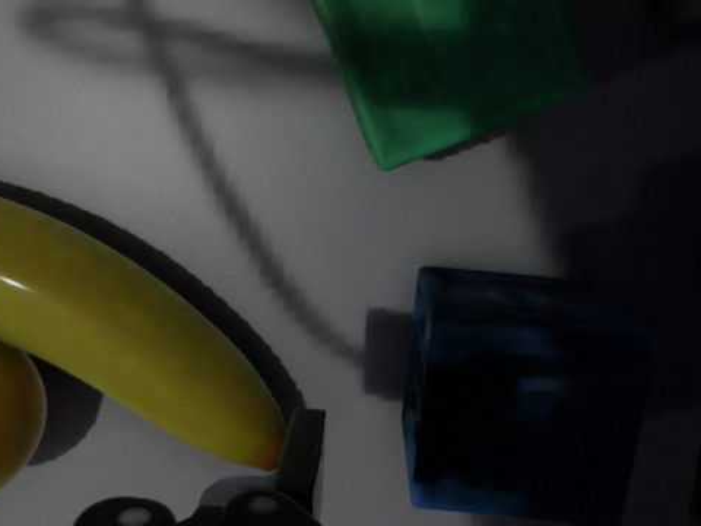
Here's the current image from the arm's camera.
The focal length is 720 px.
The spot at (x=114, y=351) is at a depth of 20.0 centimeters.
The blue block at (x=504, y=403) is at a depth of 18.6 centimeters.
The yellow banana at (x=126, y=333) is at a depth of 20.0 centimeters.
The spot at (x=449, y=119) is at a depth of 17.0 centimeters.
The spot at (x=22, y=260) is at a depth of 19.6 centimeters.
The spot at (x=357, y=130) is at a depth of 22.3 centimeters.
